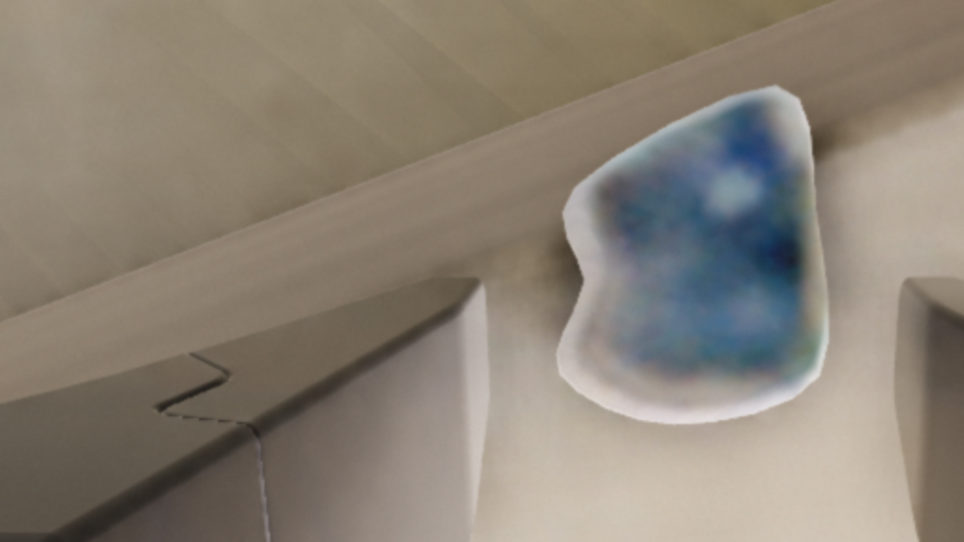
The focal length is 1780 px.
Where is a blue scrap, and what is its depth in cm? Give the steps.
Position in the image: (715, 323)
Edges: (581, 271), (821, 244)
Apparent span = √((821 - 581)² + (271 - 244)²) = 242 px
Real span ≈ 1.8 cm
Depth = focal length · real span / apparent span = 1780 · 1.8 / 242 = 13.2 cm
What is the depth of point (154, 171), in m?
0.17
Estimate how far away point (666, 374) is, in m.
0.14
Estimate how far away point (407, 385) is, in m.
0.10
